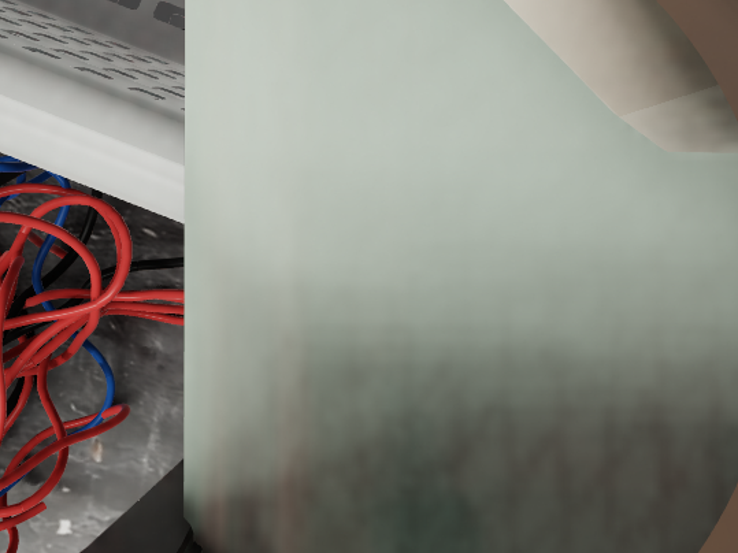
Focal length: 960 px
What's the z-distance of the red cable near column 137, row 308 from the camera? Use a full sentence.
Answer: The distance between the camera and the red cable near column 137, row 308 comes out to 10.2 inches.
Which of pixel column 92, row 329 and pixel column 233, row 51 is at the front, depth-wise? Use a full sentence.
Answer: Between pixel column 92, row 329 and pixel column 233, row 51, the one that comes first in depth is pixel column 233, row 51.
Next, the distance between pixel column 181, row 403 and the red cable near column 137, row 308. Use a full sentence.
Answer: Pixel column 181, row 403 and the red cable near column 137, row 308 sit about 1.8 inches from each other.
Is pixel column 181, row 403 less than 20 inches from the camera? Write 1 for yes and 0 for no.
Answer: 1
I need the depth offset of pixel column 71, row 505 relative to pixel column 677, row 490, please. Use a full sentence.
Answer: The offset in depth of pixel column 71, row 505 relative to pixel column 677, row 490 is 8.1 inches.
Let me know the depth of pixel column 188, row 512. Use a full sentence.
Answer: Pixel column 188, row 512 appears at a camera distance of 3.6 inches.
Need depth of pixel column 163, row 170 from the camera. Tell me briefly.
Answer: The camera depth at pixel column 163, row 170 is 6.3 inches.
